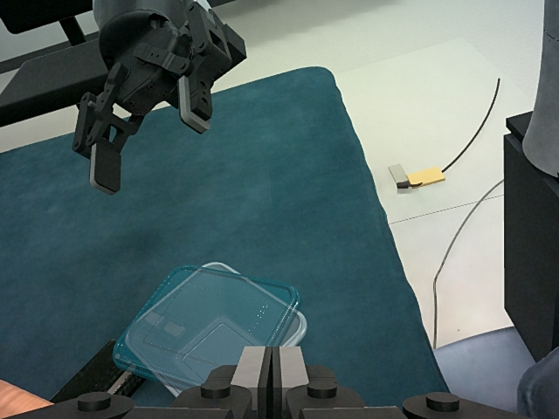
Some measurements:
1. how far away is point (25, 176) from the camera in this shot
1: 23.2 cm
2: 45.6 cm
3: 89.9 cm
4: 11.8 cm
3
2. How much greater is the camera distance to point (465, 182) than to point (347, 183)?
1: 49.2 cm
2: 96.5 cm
2
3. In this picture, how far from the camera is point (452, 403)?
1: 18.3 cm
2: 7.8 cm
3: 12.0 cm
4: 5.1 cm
2
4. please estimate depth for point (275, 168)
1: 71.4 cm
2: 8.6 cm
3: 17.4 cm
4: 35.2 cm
1
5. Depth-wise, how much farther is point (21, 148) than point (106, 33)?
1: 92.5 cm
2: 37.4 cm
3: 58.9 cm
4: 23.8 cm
3
